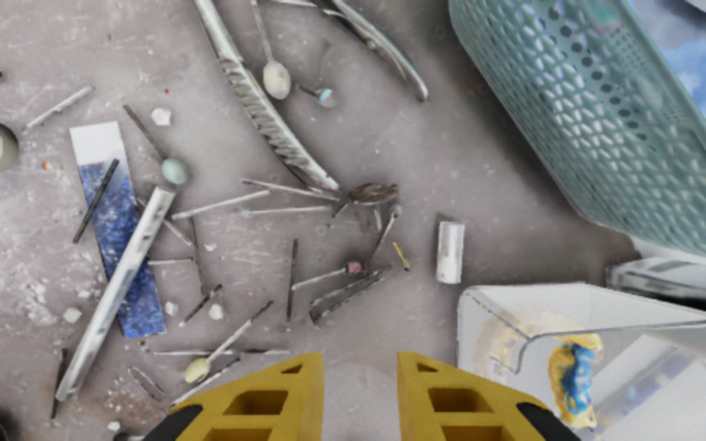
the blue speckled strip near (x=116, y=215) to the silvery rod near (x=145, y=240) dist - 0.02 m
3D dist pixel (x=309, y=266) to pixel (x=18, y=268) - 0.14 m
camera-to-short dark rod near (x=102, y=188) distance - 0.14 m
